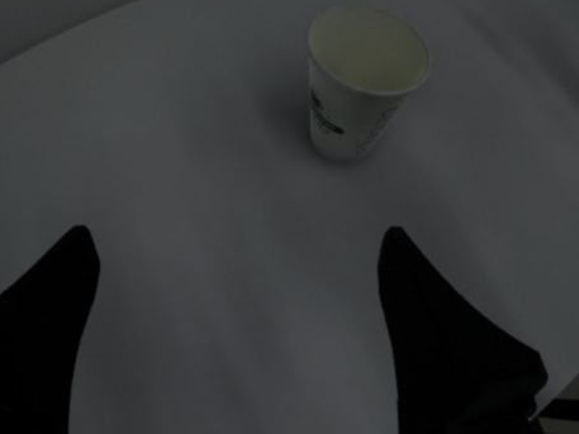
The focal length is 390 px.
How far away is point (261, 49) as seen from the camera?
0.38 m

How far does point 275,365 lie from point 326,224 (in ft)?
0.39

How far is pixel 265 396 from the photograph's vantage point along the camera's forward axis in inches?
10.43

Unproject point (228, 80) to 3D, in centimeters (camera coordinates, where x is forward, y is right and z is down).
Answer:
(36.1, -5.9, -13.4)

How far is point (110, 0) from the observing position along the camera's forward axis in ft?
1.32

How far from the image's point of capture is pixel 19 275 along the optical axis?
0.28m

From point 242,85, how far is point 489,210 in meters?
0.26

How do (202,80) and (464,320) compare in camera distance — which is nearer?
(464,320)

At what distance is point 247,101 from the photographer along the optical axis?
353 millimetres

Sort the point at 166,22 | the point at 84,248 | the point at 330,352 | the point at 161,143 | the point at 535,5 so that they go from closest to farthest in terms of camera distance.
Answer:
the point at 84,248 → the point at 330,352 → the point at 161,143 → the point at 166,22 → the point at 535,5

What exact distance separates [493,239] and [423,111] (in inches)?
5.57

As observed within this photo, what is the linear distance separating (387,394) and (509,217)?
7.82 inches

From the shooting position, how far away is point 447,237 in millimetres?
318

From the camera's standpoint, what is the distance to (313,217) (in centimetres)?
31.7

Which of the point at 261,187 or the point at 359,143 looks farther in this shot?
the point at 261,187

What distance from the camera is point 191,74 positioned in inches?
14.25

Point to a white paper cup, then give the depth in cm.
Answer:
[349, 71], 30.9 cm

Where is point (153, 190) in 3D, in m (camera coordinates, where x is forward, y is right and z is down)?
(0.316, -0.115, -0.023)
